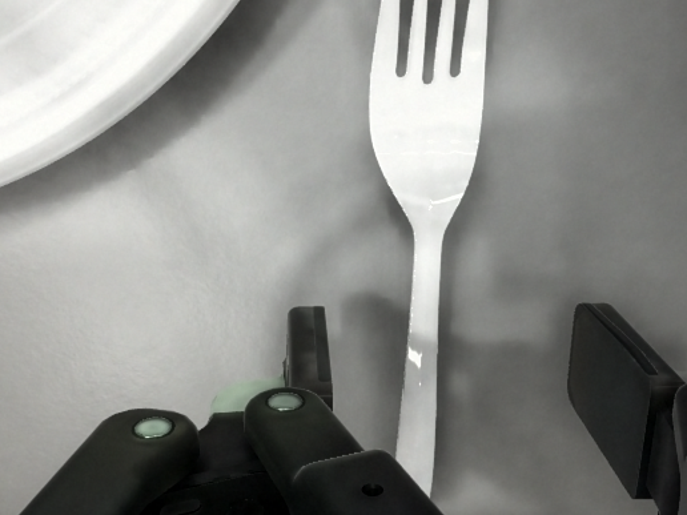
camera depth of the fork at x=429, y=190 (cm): 17.4
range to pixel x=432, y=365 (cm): 18.7
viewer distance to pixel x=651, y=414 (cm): 13.4
